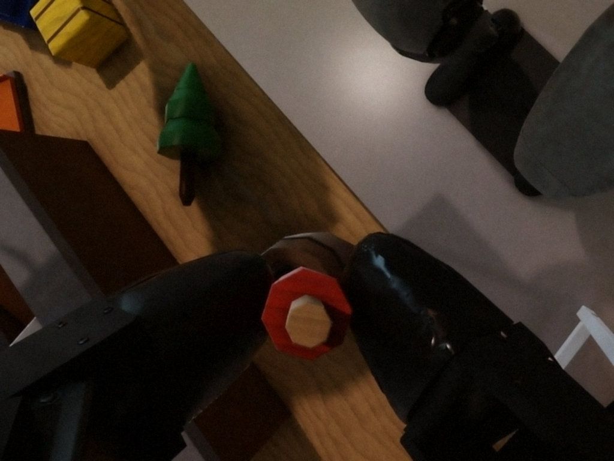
<question>Let me know the depth of the fir at (189, 95).</question>
<answer>Around 22.5 cm</answer>
<question>Let me know the depth of the yellow block at (64, 20).</question>
<answer>Around 23.5 cm</answer>
<question>Let me know the depth of the point at (445, 99).</question>
<answer>Around 91.5 cm</answer>
<question>Let me know the depth of the point at (170, 135).</question>
<answer>Around 22.0 cm</answer>
<question>Let me know the depth of the point at (108, 238).</question>
<answer>Around 22.6 cm</answer>
<question>Let me know the depth of the point at (23, 217).</question>
<answer>Around 20.3 cm</answer>
<question>Distance between the fir at (189, 95) and the yellow block at (64, 20) please</question>
<answer>Around 7.5 cm</answer>
<question>What's the range from the camera to the point at (369, 299)?</question>
<answer>Around 8.5 cm</answer>
